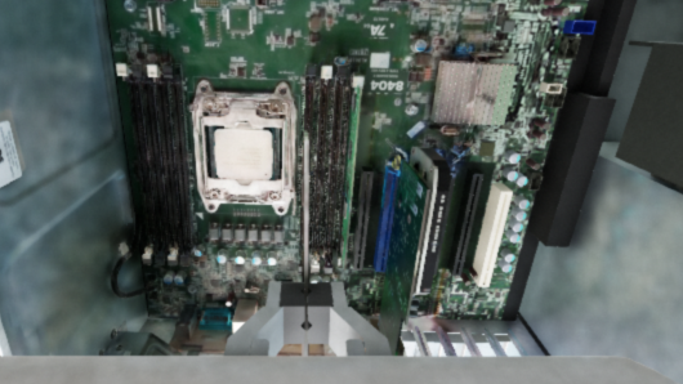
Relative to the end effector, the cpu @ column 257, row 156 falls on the left.
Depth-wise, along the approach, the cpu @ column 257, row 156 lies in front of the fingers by 136 mm.
